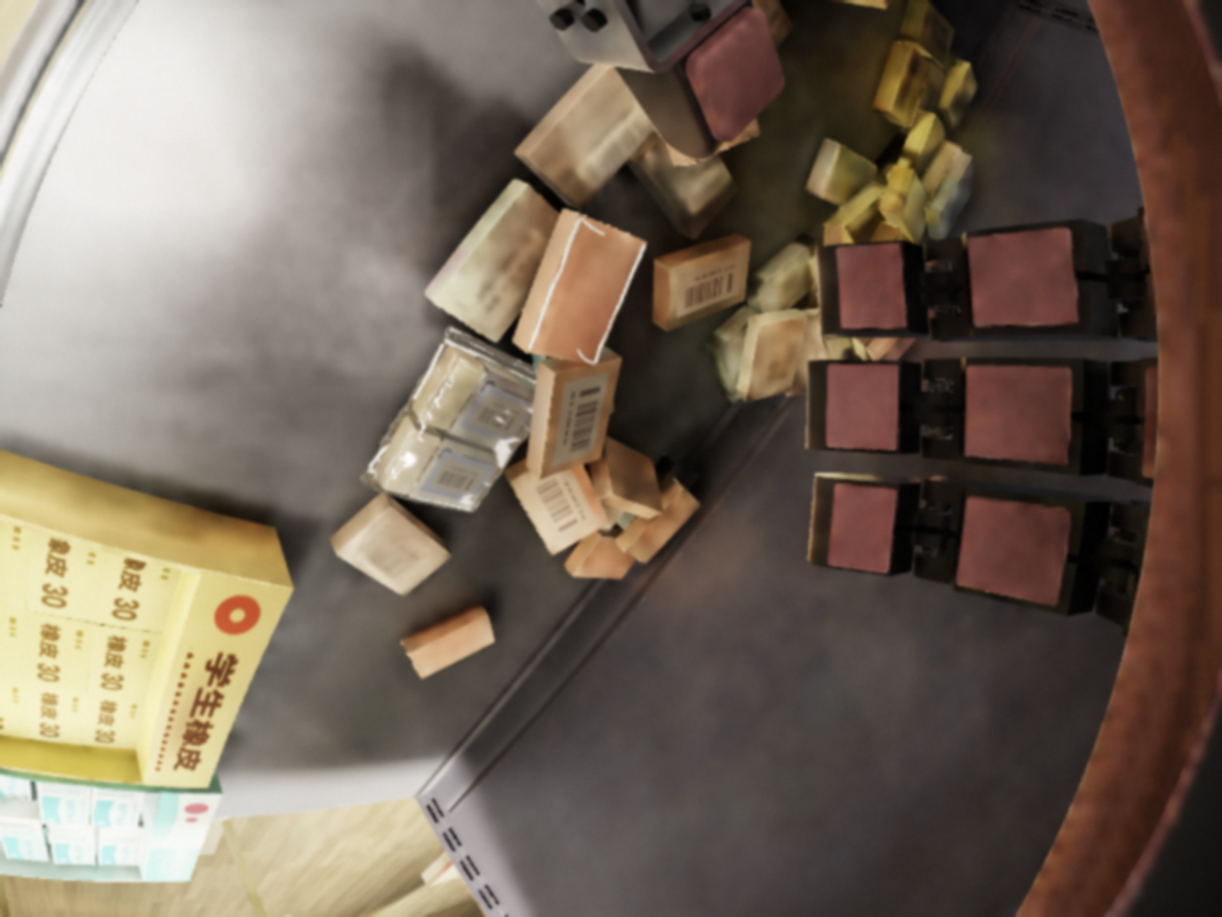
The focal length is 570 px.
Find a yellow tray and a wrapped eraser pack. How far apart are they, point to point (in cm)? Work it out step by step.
Yellow tray: at (78, 508), depth ≈ 9.9 cm
Wrapped eraser pack: at (433, 446), depth ≈ 16.6 cm
Gap across the image ≈ 8.2 cm
Depth gap = 16.6 − 9.9 = 6.7 cm
Straight-line distance = √(gap across the image² + depth gap²) = √(8.2² + 6.7²) = 10.6 cm
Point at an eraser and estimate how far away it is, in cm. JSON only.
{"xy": [847, 166], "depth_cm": 21.0}
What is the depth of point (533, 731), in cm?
31.2
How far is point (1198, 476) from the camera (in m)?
0.01
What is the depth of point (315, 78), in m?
0.10
